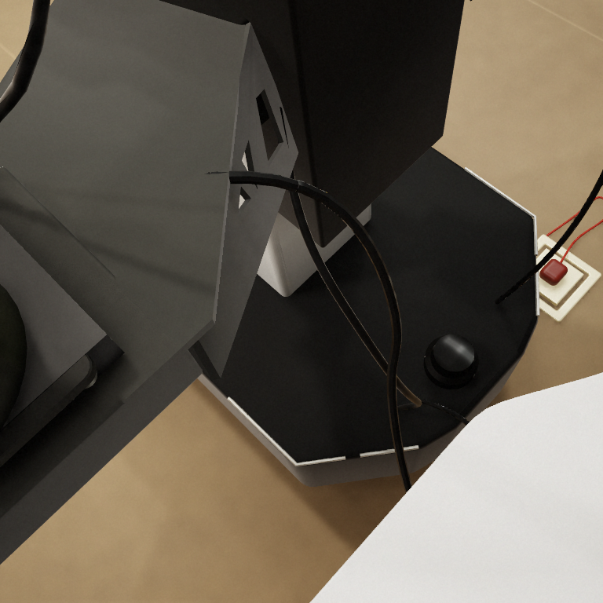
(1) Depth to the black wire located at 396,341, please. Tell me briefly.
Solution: 33.4 centimetres or so.
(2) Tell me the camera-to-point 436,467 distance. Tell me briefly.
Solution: It's about 20.9 centimetres away.
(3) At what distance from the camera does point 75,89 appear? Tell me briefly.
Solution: Estimated at 29.7 centimetres.
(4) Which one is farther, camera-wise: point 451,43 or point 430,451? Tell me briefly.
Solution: That's point 430,451.
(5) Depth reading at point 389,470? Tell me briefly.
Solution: About 82.5 centimetres.
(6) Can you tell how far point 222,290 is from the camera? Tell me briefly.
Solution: It's about 23.4 centimetres away.
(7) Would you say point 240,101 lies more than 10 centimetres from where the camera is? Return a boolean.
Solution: true
